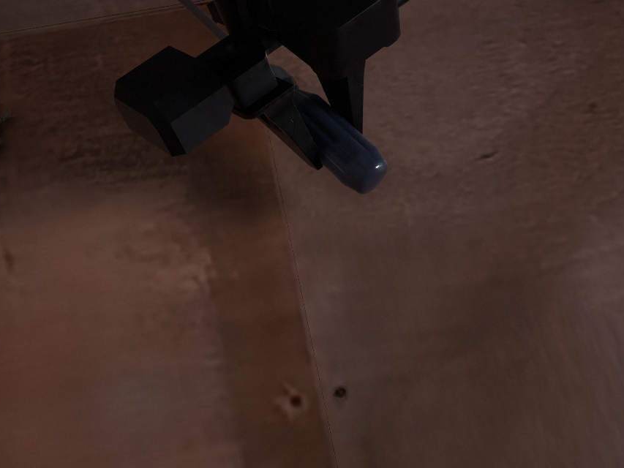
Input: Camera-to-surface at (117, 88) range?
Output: 475 mm.
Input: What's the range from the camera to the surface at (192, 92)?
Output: 448 mm.
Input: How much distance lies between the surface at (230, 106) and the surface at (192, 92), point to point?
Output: 20 mm.
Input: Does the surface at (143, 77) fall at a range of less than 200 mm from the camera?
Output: No.
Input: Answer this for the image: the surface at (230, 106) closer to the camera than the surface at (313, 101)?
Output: Yes.
